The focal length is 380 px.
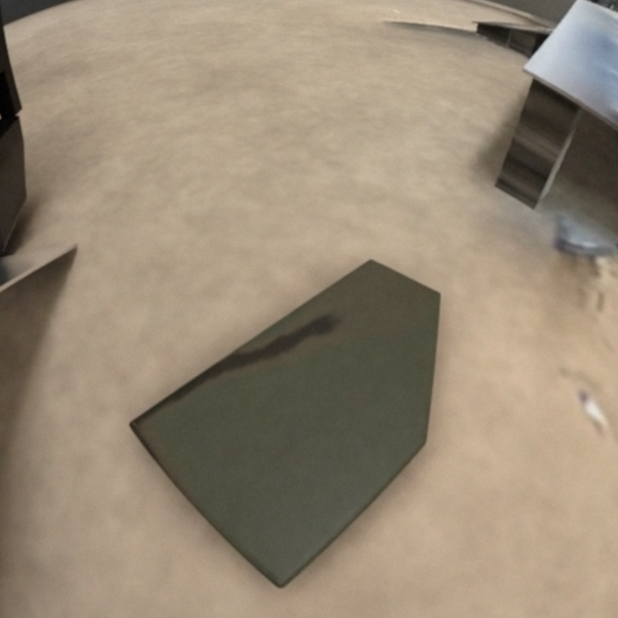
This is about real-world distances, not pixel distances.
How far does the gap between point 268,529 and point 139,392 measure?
0.058 meters

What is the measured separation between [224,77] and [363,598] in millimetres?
340

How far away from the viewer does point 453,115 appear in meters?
0.240

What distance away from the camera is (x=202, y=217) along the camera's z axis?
158 millimetres

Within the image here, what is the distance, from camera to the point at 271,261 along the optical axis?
0.465 feet

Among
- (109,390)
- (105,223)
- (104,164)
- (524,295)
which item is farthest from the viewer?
(104,164)

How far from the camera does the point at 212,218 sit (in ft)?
0.515

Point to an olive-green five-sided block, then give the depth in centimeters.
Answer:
(295, 450), 8.7 centimeters

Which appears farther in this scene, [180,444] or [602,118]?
[602,118]

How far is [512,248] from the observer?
150 millimetres

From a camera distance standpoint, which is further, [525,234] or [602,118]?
[525,234]

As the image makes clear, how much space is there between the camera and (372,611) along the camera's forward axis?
0.072 meters

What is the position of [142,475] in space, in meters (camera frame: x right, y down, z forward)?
(-0.046, 0.045, 0.093)

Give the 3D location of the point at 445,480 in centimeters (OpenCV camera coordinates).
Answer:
(3.6, 4.7, 9.3)

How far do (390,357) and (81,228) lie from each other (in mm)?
146

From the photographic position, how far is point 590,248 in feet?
0.503

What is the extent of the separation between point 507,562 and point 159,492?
93mm

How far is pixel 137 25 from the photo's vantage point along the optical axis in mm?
498
